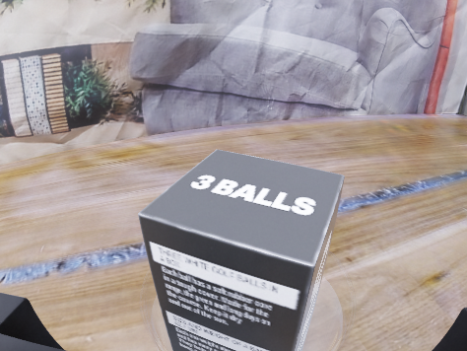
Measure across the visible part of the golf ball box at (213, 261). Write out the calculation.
True size ≈ 4.5 cm
Endpoints: (145, 246), (320, 285)
Size in pixels = √((320 - 145)² + (285 - 246)²) = 179 px
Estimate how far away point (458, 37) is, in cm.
56.4
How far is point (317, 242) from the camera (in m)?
0.067
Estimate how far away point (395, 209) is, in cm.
31.5
